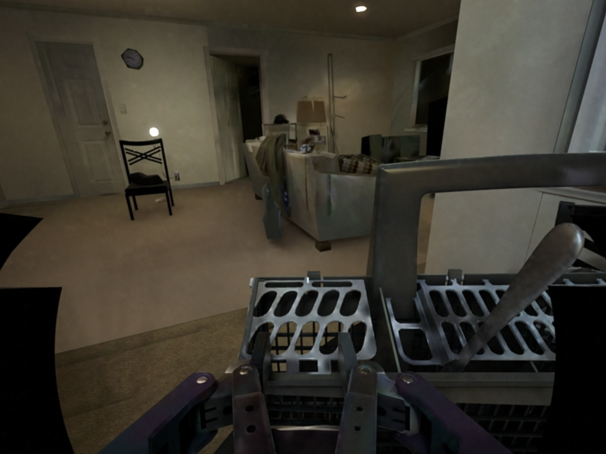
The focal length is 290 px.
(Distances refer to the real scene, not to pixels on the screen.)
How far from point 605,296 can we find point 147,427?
0.424ft

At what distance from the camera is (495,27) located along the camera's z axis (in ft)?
2.772

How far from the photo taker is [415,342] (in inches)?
14.62

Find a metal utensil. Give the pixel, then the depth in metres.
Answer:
[557, 251], 0.125 metres

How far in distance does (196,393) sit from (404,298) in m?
0.162

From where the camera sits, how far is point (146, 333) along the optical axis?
4.840ft

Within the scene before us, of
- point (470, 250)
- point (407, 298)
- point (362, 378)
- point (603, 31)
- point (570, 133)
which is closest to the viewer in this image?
point (362, 378)

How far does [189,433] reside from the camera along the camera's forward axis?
12.5 cm

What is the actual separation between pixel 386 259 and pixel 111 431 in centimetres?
127.6

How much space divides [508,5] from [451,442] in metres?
1.121

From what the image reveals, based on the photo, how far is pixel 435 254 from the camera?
1.192 meters

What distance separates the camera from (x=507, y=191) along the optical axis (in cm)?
88.2

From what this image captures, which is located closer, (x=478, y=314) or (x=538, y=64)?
(x=478, y=314)

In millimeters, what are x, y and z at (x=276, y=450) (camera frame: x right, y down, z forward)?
(-9, 74, 95)

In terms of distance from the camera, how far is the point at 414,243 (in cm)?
21.7

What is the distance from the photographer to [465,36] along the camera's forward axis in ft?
3.064

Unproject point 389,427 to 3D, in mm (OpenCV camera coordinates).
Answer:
(38, 87, 124)

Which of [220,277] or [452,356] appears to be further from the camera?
[220,277]
